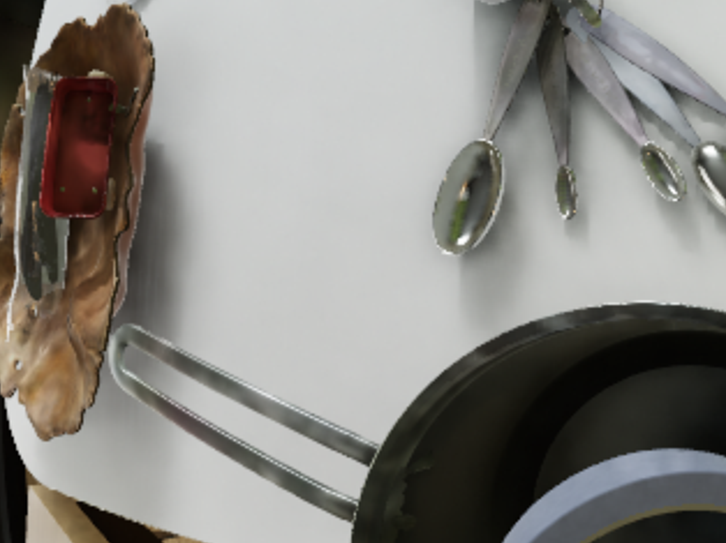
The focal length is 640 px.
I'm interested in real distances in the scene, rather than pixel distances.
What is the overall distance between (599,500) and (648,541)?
5.03 inches

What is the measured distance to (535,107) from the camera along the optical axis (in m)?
0.27

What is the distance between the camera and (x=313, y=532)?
0.33 m

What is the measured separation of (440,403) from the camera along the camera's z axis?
17.7 cm

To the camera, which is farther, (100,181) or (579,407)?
(100,181)

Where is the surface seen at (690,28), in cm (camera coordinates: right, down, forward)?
(13.6, -10.5, 23.3)

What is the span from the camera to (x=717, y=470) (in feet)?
0.39

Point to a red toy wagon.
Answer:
(93, 192)

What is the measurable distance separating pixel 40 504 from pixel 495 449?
45.0 cm

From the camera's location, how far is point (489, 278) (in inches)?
10.98

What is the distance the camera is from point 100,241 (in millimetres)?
460

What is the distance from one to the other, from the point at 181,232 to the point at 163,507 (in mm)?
185

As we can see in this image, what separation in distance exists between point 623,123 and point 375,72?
0.461ft

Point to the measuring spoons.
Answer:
(475, 186)

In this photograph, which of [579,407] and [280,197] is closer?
[579,407]

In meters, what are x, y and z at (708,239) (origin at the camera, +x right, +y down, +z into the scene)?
(0.134, -0.013, 0.223)

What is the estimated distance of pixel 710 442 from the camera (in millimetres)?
211

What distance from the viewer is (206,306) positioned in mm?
391
